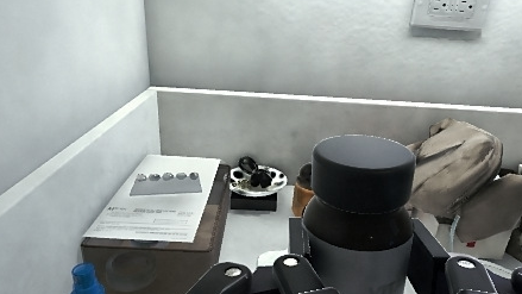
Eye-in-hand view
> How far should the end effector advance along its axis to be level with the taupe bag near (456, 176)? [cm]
About 25.9 centimetres.
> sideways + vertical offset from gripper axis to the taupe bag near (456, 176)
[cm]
Move 16.8 centimetres to the right and 5.2 centimetres down.
